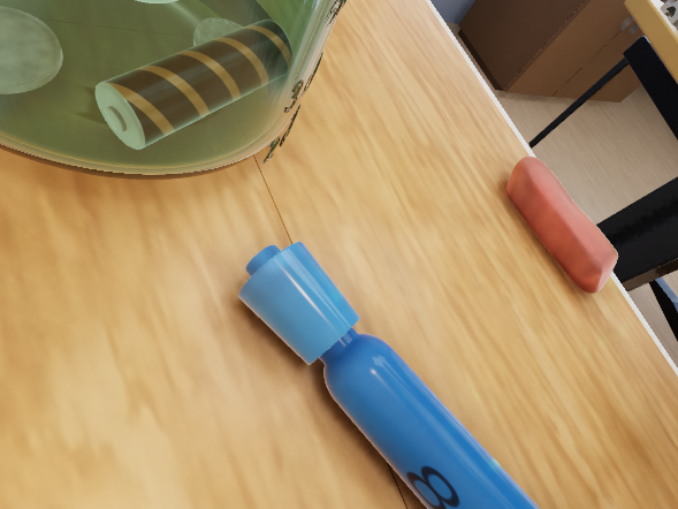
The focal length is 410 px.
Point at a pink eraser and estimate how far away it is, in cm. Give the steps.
Pixel: (583, 263)
Edges: (514, 168), (606, 280)
Span in the image = √((606 - 514)² + (280 - 168)²) = 145 px
Real span ≈ 5.4 cm
Distance = focal length × real span / span in the image = 410 × 5.4 / 145 = 15.3 cm
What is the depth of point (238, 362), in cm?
8.8
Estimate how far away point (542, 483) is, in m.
0.11
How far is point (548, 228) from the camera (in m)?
0.15
